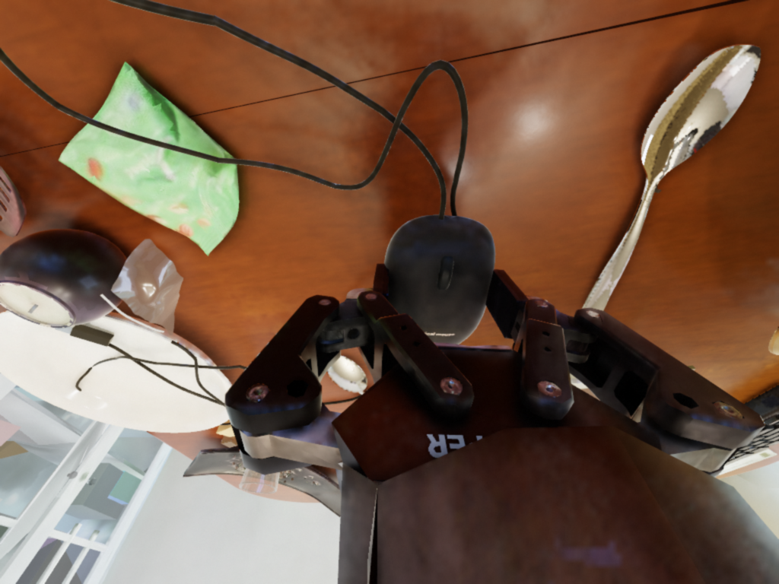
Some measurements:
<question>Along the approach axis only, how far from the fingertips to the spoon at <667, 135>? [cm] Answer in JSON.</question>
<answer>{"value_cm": 4.2}</answer>
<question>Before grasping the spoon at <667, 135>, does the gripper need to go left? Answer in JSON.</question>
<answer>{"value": false}</answer>
